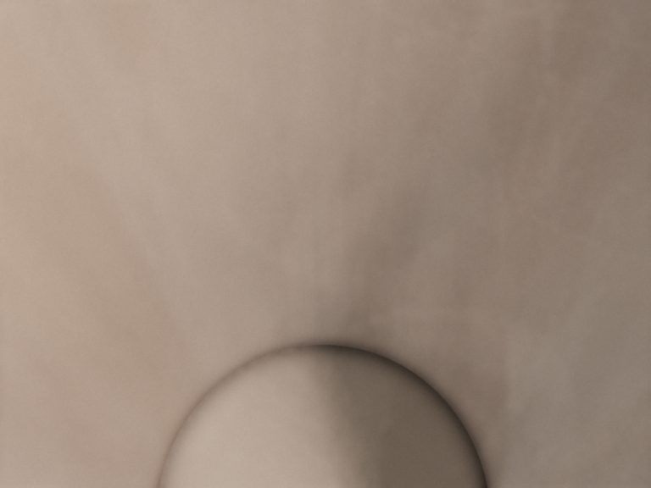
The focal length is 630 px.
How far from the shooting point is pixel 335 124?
0.281 feet

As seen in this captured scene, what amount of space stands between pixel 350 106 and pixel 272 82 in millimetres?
11

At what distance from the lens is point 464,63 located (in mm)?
74

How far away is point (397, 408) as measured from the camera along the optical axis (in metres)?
0.12

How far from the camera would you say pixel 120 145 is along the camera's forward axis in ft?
0.25

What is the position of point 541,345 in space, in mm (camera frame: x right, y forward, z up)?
(31, 89, -14)

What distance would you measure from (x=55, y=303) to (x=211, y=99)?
3.2 cm

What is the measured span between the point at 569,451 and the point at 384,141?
1.92 inches

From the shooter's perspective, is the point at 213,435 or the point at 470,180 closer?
the point at 470,180

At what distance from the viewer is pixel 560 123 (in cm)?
7.1

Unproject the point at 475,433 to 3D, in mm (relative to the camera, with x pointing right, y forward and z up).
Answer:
(28, 116, -35)

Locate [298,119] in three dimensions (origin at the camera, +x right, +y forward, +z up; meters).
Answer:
(-0.004, 0.085, 0.017)

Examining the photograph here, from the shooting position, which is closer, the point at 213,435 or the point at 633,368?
the point at 633,368

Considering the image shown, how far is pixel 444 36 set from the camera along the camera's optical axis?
0.07 meters

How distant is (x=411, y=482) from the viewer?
0.373 ft

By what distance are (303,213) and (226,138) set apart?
2.0 cm

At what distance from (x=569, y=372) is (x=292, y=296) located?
1.98 inches

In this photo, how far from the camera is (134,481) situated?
0.339 feet

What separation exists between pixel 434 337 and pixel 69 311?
0.204 feet

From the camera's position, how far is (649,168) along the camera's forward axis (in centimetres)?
6.4
